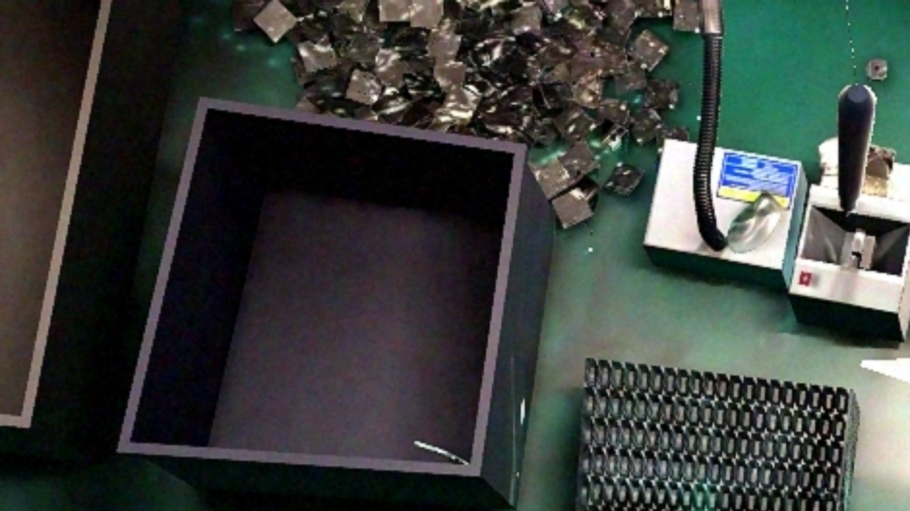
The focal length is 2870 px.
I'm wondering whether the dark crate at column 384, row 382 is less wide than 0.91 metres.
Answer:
yes
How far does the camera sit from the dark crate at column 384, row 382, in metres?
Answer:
3.39 metres
